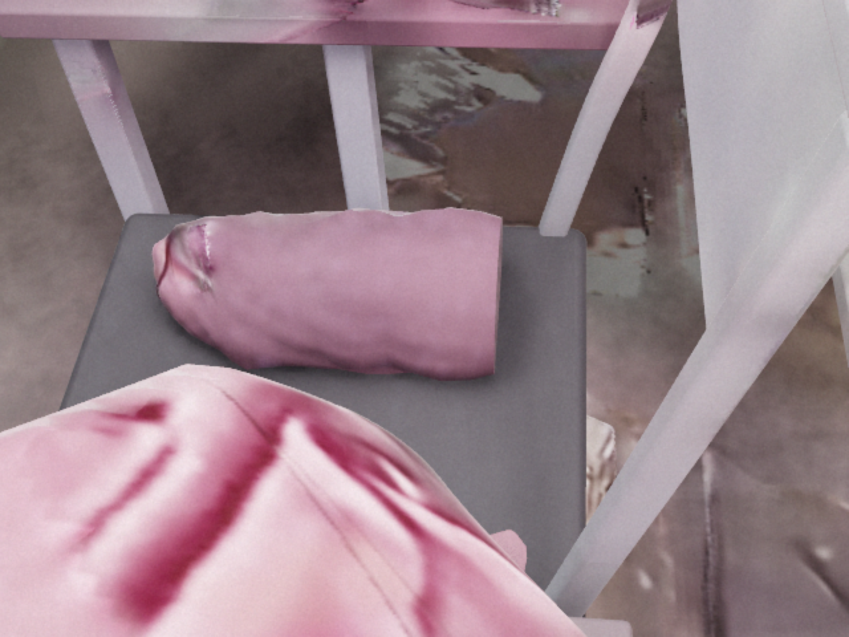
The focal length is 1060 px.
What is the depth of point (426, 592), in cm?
29.8
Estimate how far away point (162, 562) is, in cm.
27.4
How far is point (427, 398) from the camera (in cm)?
75.3
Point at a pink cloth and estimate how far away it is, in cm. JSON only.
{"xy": [259, 293], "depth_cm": 73.7}
